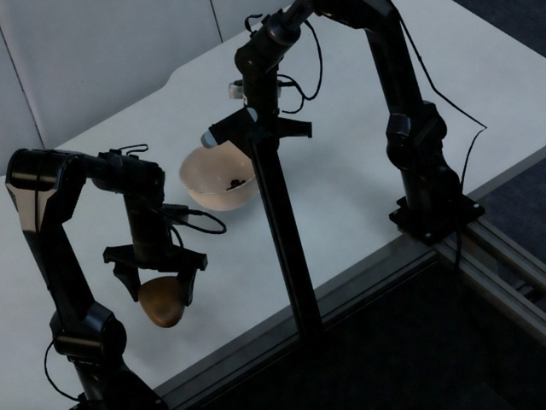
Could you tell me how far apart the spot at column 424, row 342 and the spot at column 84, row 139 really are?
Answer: 0.91 metres
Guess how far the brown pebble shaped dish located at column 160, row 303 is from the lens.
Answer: 3.16 metres
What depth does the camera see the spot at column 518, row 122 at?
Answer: 3.50 metres
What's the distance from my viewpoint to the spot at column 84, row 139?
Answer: 3.72 metres
